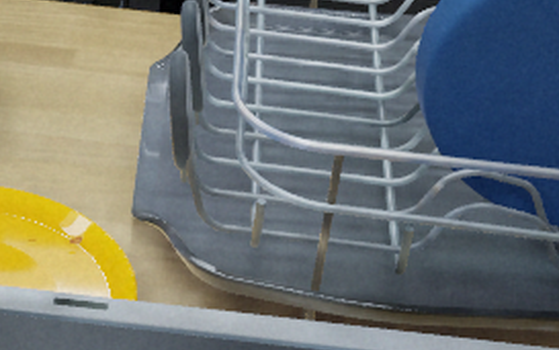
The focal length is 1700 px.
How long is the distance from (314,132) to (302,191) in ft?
0.211

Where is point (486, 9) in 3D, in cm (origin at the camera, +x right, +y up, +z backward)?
(9.9, 7.9, -81.8)

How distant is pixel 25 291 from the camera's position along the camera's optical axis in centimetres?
68.8

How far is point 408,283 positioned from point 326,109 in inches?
6.84

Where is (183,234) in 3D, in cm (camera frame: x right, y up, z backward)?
(-5.2, -3.2, -91.3)

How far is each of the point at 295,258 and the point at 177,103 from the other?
0.128 meters

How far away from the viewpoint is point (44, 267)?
89.7cm

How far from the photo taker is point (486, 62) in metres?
0.839

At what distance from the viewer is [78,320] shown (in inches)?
26.81

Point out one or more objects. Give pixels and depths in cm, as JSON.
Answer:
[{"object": "gray dish rack", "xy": [293, 185], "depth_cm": 96.1}]

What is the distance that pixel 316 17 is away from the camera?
1.069m

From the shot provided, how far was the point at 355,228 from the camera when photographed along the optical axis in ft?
3.052

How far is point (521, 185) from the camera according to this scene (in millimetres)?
883

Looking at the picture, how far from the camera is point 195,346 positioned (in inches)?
27.08
